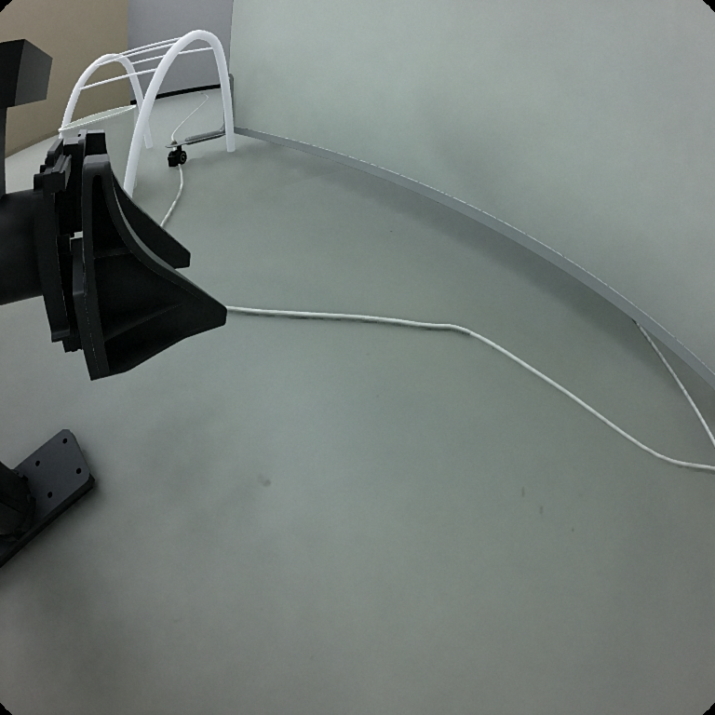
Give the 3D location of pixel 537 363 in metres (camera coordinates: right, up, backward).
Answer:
(0.243, -0.008, -0.419)

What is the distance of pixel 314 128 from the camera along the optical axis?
649mm

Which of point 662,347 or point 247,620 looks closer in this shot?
point 247,620

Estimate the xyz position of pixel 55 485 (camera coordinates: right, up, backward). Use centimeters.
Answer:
(-27.1, -11.5, -20.8)

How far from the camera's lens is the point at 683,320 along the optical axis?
36.4cm

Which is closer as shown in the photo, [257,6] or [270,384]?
[270,384]

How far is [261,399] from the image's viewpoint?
32.9cm

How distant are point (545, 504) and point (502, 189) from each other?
0.47 metres

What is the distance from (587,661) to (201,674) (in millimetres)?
331

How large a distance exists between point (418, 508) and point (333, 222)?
506 mm

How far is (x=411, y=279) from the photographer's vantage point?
0.50m

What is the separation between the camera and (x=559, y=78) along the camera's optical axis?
0.31m

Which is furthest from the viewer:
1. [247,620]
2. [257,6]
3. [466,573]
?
[257,6]

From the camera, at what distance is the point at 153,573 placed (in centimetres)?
20.2

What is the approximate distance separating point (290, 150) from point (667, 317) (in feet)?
3.44

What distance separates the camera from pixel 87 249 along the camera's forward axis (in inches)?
3.70

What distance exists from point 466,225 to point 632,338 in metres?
0.42

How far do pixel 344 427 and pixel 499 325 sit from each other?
0.917 ft

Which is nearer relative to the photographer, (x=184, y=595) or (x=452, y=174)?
(x=184, y=595)

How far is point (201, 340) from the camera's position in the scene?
14.54 inches

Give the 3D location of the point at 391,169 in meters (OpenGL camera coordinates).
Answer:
(0.066, 0.366, -0.598)

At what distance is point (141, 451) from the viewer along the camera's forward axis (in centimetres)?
27.0

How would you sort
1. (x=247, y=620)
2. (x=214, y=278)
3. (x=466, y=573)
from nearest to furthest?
(x=247, y=620) < (x=466, y=573) < (x=214, y=278)
